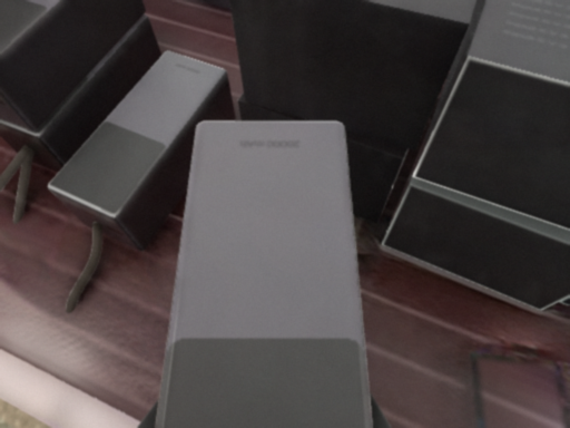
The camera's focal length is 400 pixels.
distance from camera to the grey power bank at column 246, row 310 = 10.5 cm
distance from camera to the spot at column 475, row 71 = 14.0 cm
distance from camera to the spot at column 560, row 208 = 17.6 cm
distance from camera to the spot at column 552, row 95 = 13.5 cm
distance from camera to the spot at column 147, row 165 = 23.8 cm
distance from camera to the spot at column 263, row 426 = 9.2 cm
